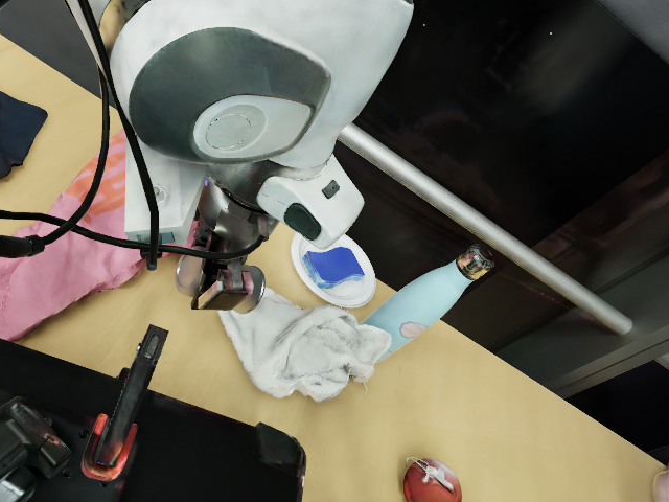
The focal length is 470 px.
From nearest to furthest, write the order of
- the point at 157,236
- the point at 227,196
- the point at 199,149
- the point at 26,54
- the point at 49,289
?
the point at 199,149, the point at 157,236, the point at 227,196, the point at 49,289, the point at 26,54

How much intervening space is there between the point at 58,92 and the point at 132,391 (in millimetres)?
614

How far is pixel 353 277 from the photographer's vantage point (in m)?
0.837

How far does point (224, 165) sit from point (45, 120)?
0.507 metres

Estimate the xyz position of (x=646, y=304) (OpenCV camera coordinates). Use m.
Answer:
(0.604, 0.104, 0.951)

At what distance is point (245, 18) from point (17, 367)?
0.952 ft

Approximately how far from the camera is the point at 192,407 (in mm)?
384

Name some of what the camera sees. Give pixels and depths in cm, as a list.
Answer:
- bottle (397,316): 67.7 cm
- white cloth (320,347): 67.1 cm
- blue sponge (343,261): 83.2 cm

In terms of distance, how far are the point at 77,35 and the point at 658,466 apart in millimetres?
1403

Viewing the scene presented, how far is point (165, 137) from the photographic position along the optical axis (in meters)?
0.236

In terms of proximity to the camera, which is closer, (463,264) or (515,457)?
(463,264)

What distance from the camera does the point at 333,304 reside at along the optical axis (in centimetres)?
79.3

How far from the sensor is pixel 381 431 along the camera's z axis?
0.694 m

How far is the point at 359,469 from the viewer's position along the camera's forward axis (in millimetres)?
638

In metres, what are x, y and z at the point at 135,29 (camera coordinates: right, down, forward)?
(-0.093, -0.103, 0.216)

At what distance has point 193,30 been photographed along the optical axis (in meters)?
0.210

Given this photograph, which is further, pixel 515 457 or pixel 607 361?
pixel 607 361

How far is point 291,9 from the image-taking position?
0.773 feet
